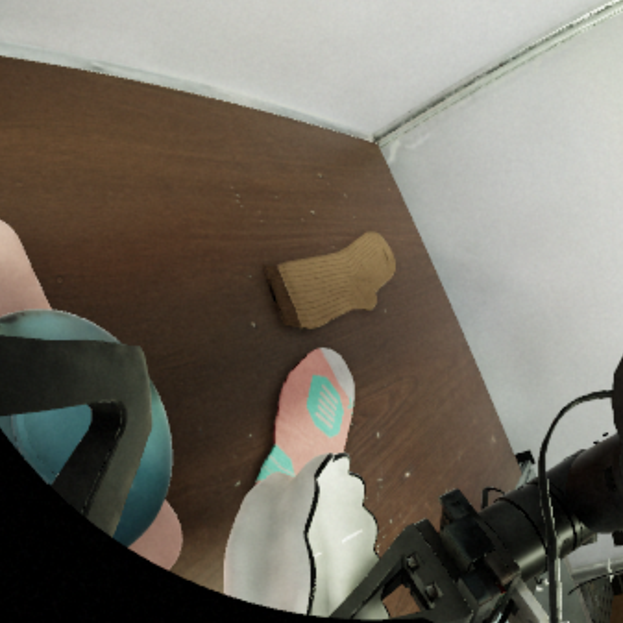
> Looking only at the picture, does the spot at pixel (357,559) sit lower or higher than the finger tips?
lower
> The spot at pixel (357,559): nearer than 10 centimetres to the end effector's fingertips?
no
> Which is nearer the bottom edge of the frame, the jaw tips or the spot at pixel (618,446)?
the spot at pixel (618,446)
